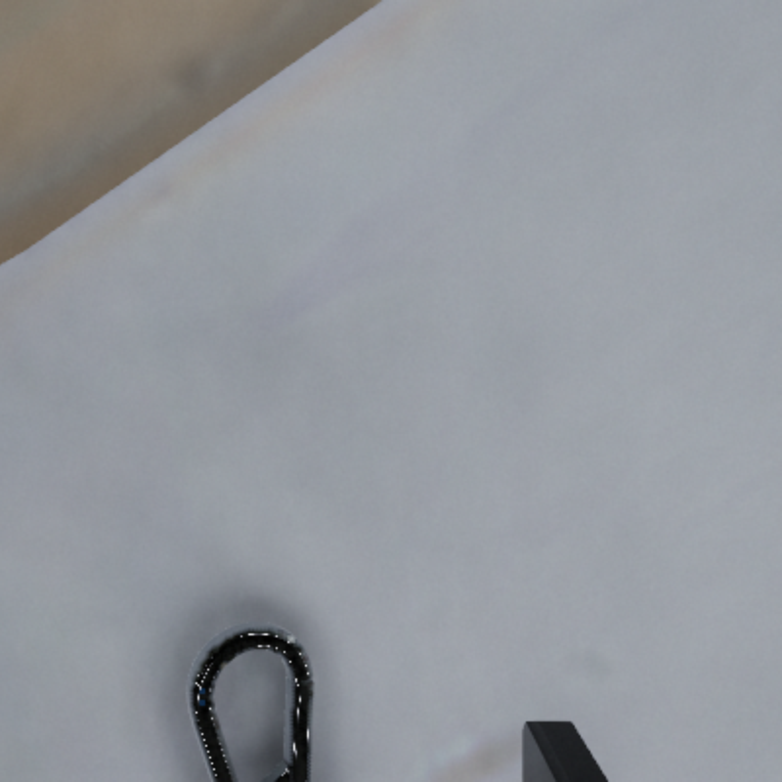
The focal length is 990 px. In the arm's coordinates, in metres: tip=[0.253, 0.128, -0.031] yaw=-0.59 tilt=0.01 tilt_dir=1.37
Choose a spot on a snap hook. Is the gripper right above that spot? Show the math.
Snap hook: pixel (282, 646)
Where the gripper would land: (245, 670)
Gap right in the picture: about 0.007 m
Gap up in the picture: about 0.008 m
Picture right, in the arm's axes = (cos(yaw), sin(yaw)) = (cos(-0.59), sin(-0.59)) = (0.831, -0.556)
Picture up, in the arm's axes = (-sin(yaw), cos(yaw)) = (0.556, 0.831)
Move = gap right * picture right + gap up * picture up = 0.007 * (0.831, -0.556) + 0.008 * (0.556, 0.831) = (0.010, 0.003) m
New position = tip + move = (0.253, 0.128) + (0.010, 0.003) = (0.263, 0.131) m
Distance to move = sqrt(0.010^2 + 0.003^2) = 0.010 m
Lined up (within 0.02 m)? 0.010 < 0.02, so yes
